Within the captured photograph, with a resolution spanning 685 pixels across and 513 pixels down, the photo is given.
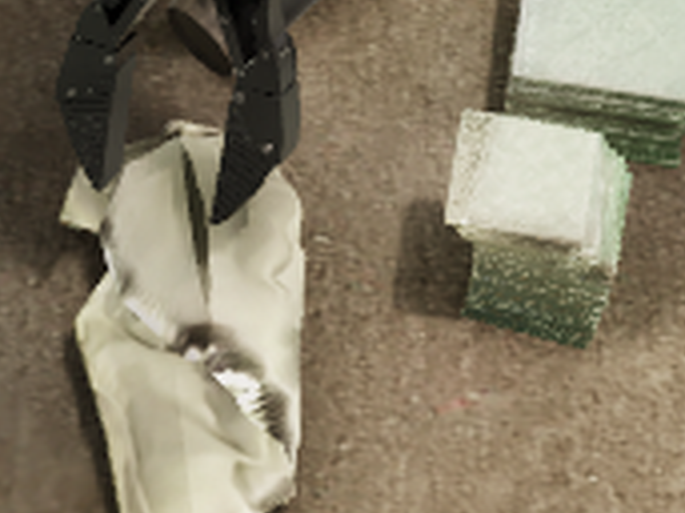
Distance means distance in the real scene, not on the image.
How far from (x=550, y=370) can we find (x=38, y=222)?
0.885ft

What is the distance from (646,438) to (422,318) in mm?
128

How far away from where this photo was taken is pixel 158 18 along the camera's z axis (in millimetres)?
1986

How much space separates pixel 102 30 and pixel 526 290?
0.254 m

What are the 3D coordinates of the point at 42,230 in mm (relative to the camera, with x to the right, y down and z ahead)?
(-152, -13, 1906)

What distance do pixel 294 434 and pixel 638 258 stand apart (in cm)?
21.8

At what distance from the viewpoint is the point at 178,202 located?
1838mm

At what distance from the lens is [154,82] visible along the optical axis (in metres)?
1.963

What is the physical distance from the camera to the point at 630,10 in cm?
193.8

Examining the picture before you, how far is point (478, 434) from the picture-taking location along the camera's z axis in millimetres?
1858

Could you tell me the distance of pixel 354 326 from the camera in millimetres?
1888

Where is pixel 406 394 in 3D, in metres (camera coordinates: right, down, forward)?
(0.032, 0.068, 1.868)

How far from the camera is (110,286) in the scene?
6.074 ft

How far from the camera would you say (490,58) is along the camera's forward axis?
198.8 centimetres

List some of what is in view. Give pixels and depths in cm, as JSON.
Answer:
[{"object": "crumpled beige-grey cloth", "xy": [198, 454], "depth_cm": 180.0}]
